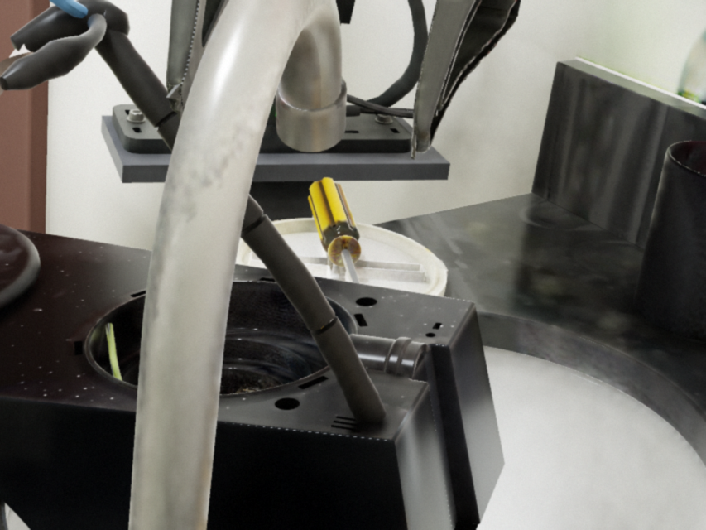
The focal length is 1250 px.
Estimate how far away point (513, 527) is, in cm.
66.1
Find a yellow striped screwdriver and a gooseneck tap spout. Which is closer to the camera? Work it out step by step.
Yellow striped screwdriver: at (324, 200), depth ≈ 70.2 cm
Gooseneck tap spout: at (293, 36), depth ≈ 27.3 cm
Compare the depths: 27.3 < 70.2
Closer: gooseneck tap spout
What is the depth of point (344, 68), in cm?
100.7
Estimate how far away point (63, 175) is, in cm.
147.5
